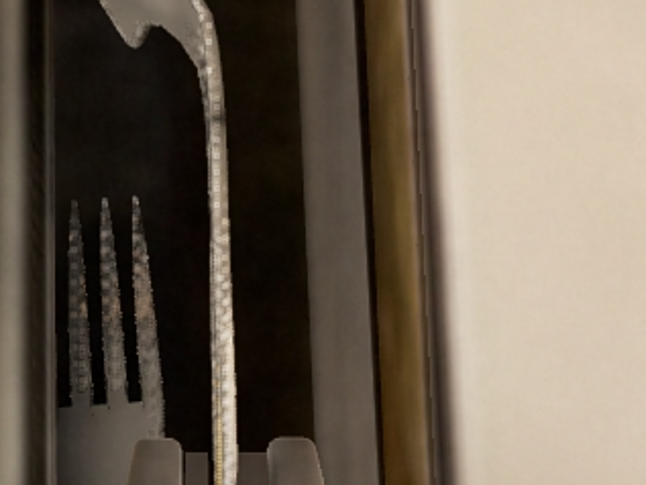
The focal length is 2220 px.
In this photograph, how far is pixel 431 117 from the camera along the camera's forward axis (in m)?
0.243

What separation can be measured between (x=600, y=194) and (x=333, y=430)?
0.156m

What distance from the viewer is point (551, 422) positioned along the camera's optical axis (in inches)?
9.19

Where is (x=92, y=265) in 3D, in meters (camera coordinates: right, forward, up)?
(-0.048, 0.462, -0.005)

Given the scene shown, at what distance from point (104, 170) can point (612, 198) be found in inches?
9.48

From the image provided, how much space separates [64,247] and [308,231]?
0.052m

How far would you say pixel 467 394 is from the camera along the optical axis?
23.4cm

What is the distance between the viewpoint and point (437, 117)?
0.797ft

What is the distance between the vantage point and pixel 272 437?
0.454 m

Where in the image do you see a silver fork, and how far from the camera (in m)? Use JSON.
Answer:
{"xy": [102, 457], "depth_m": 0.446}

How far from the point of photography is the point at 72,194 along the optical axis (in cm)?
46.7

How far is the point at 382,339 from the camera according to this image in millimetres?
290

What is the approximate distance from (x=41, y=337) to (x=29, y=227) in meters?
0.017

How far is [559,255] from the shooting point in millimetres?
239

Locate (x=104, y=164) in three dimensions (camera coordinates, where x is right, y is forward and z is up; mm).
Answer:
(-46, 469, 17)
